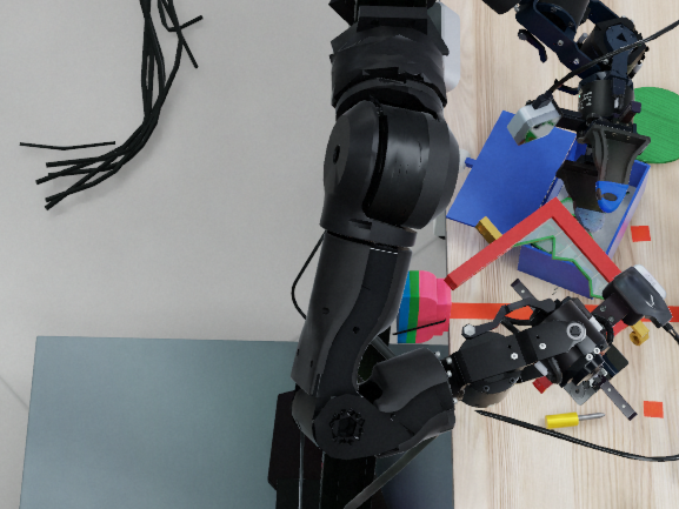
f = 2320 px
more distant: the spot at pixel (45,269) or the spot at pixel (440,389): the spot at pixel (45,269)
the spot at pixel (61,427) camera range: 2.91 metres
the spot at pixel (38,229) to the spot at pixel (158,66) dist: 0.33 metres
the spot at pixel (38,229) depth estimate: 3.34 metres
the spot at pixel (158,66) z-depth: 3.48 metres
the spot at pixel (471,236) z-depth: 2.49 metres
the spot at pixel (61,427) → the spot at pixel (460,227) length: 0.68 metres
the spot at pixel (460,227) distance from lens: 2.49 metres
